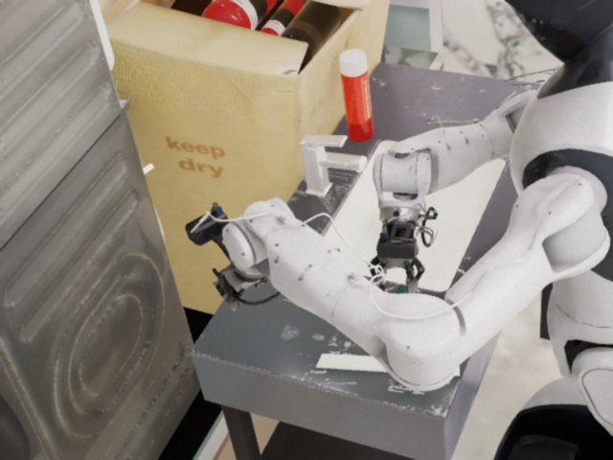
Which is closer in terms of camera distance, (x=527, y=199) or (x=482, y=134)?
(x=527, y=199)

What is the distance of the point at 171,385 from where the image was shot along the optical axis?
249.5 centimetres

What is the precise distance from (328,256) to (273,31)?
46.46 inches

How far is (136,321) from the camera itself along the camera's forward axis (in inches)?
90.08

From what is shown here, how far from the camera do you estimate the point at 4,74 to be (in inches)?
67.97

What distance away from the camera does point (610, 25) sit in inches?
59.91

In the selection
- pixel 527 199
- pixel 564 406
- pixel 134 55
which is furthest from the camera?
pixel 564 406

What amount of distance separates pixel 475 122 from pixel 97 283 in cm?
82.2

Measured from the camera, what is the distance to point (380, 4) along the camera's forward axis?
8.219 ft

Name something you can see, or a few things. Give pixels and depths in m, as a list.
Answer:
- silver tap [323,160]: 2.224 m
- squeegee [347,365]: 1.908 m
- red spray can [362,120]: 2.377 m

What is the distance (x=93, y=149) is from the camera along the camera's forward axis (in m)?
2.021

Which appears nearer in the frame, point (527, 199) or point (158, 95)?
point (527, 199)

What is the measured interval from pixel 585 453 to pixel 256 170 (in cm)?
102.1

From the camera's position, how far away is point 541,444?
247.7 centimetres

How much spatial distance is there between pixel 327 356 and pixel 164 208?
2.739 feet

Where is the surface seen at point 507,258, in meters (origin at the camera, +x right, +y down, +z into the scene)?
(0.280, 0.039, 1.458)

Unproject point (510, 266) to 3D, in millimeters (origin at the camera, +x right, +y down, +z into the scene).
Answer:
(282, 51, 1449)

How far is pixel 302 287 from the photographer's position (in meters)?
1.493
